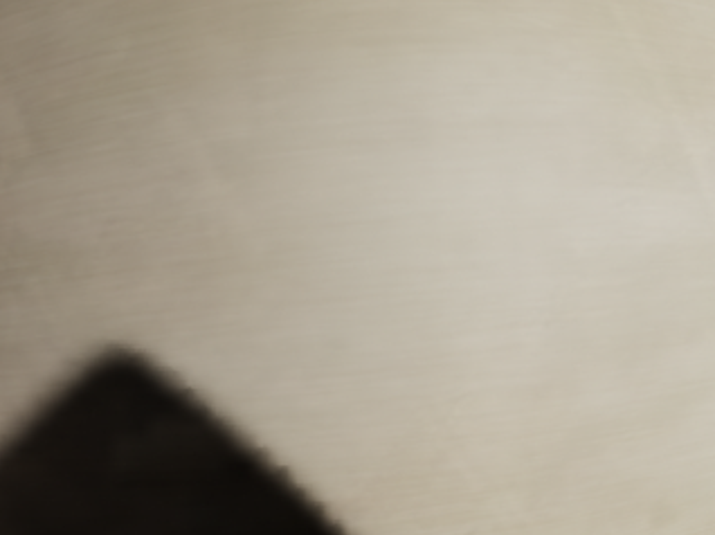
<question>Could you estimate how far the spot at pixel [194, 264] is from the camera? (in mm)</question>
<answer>100 millimeters</answer>
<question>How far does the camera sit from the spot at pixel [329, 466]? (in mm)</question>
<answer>106 millimeters</answer>
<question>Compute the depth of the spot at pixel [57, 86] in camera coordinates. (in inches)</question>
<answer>3.7 inches</answer>
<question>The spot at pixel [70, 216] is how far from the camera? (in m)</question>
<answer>0.097 meters</answer>
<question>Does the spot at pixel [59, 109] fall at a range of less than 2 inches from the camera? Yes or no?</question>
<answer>no</answer>
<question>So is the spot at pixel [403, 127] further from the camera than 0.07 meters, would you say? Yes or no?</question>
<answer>yes</answer>
